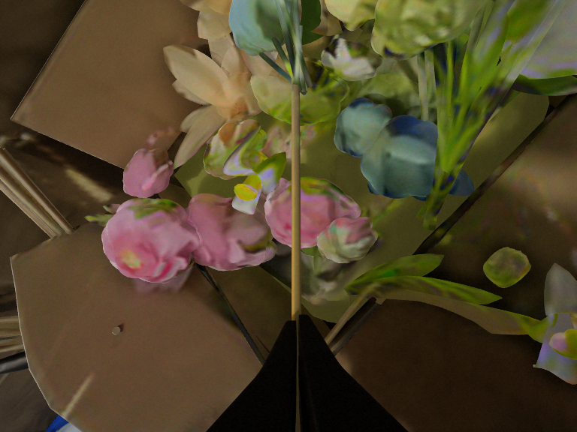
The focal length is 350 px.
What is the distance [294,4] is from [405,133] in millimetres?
63

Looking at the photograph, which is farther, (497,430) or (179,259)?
(179,259)

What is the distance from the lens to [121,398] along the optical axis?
15.1 centimetres

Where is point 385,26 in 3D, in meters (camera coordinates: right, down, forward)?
(0.032, -0.062, 0.113)

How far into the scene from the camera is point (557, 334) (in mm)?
81

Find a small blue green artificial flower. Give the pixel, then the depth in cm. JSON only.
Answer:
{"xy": [406, 160], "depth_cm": 13.8}

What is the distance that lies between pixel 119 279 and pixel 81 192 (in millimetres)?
84

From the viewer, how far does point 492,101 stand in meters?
0.118

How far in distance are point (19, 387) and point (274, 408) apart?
372 millimetres

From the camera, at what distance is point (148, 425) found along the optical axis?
148 mm

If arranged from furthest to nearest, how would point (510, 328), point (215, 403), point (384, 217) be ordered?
point (384, 217)
point (215, 403)
point (510, 328)

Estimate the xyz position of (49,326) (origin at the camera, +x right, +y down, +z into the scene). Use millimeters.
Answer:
(-116, 54, 167)

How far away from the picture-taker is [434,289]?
0.120 meters

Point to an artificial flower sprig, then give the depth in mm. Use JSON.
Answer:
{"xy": [560, 296], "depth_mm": 83}

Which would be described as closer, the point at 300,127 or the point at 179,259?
the point at 179,259

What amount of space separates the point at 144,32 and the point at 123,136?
0.060 m

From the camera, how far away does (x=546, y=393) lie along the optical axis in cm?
9.4

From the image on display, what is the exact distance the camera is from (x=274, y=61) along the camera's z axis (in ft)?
0.476

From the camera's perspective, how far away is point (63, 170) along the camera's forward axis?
0.703ft
